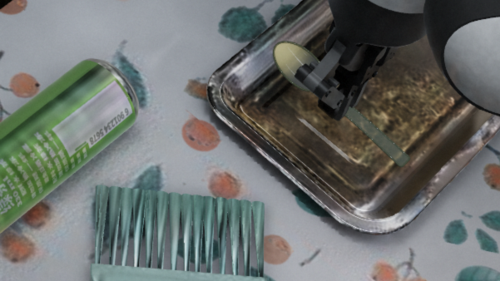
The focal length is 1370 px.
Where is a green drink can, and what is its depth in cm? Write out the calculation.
Position in the image: (78, 105)
Opposite edges: (22, 105), (76, 171)
Apparent size = sqrt((76 - 22)**2 + (171 - 105)**2) = 85 px
Actual size ~ 5.6 cm
Depth = focal length * actual size / apparent size = 1370 * 5.6 / 85 = 90.3 cm
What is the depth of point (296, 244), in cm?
96.1
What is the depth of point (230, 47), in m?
1.04
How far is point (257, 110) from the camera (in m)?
1.01
